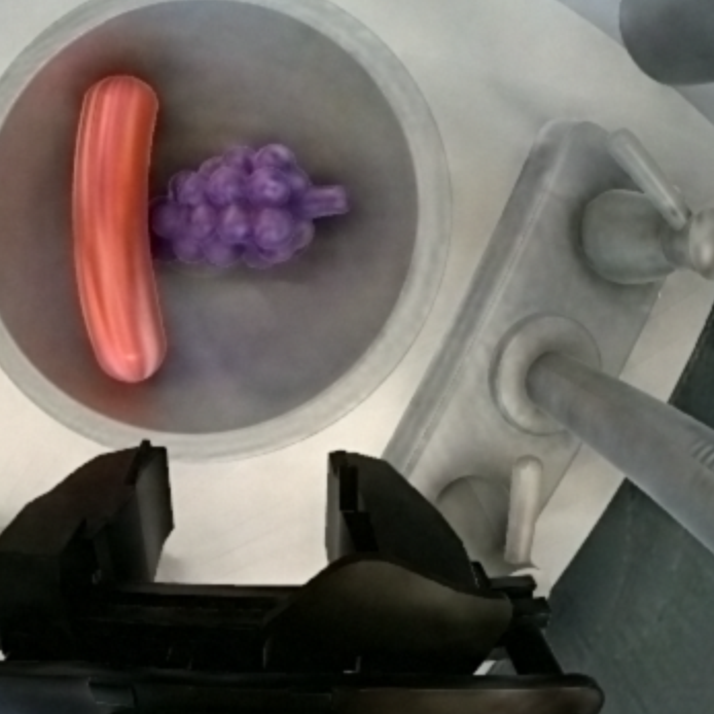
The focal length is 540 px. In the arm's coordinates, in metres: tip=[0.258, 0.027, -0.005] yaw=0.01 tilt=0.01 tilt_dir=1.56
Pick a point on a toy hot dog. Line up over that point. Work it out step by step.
Toy hot dog: pixel (120, 126)
Spot straight below the gripper: (259, 399)
Gap right in the picture ~ -0.045 m
Gap up in the picture ~ 0.094 m
Picture right, in the arm's axes = (cos(yaw), sin(yaw)) = (cos(0.01), sin(0.01)) = (1.000, 0.010)
Picture up, in the arm's axes = (-sin(yaw), cos(yaw)) = (-0.010, 1.000)
Move = gap right * picture right + gap up * picture up = -0.045 * (1.000, 0.010) + 0.094 * (-0.010, 1.000) = (-0.046, 0.094) m
New position = tip + move = (0.258, 0.027) + (-0.046, 0.094) = (0.212, 0.121) m
Distance to move = sqrt((-0.046)**2 + 0.094**2) = 0.105 m
Lined up before the move (within 0.02 m)? 0.105 >= 0.02, so no
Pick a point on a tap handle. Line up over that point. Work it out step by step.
Tap handle: pixel (624, 229)
Spot straight below the gripper: (259, 399)
Gap right in the picture ~ 0.097 m
Gap up in the picture ~ 0.064 m
Picture right, in the arm's axes = (cos(yaw), sin(yaw)) = (cos(0.01), sin(0.01)) = (1.000, 0.010)
Picture up, in the arm's axes = (-sin(yaw), cos(yaw)) = (-0.010, 1.000)
Move = gap right * picture right + gap up * picture up = 0.097 * (1.000, 0.010) + 0.064 * (-0.010, 1.000) = (0.096, 0.065) m
New position = tip + move = (0.258, 0.027) + (0.096, 0.065) = (0.354, 0.092) m
Distance to move = sqrt(0.096**2 + 0.065**2) = 0.116 m
Lined up before the move (within 0.02 m)? 0.116 >= 0.02, so no
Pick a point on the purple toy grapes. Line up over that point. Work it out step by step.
Purple toy grapes: pixel (262, 204)
Spot straight below the gripper: (259, 399)
Gap right in the picture ~ 0.001 m
Gap up in the picture ~ 0.066 m
Picture right, in the arm's axes = (cos(yaw), sin(yaw)) = (cos(0.01), sin(0.01)) = (1.000, 0.010)
Picture up, in the arm's axes = (-sin(yaw), cos(yaw)) = (-0.010, 1.000)
Move = gap right * picture right + gap up * picture up = 0.001 * (1.000, 0.010) + 0.066 * (-0.010, 1.000) = (0.000, 0.066) m
New position = tip + move = (0.258, 0.027) + (0.000, 0.066) = (0.258, 0.093) m
Distance to move = sqrt(0.000**2 + 0.066**2) = 0.066 m
Lined up before the move (within 0.02 m)? 0.066 >= 0.02, so no
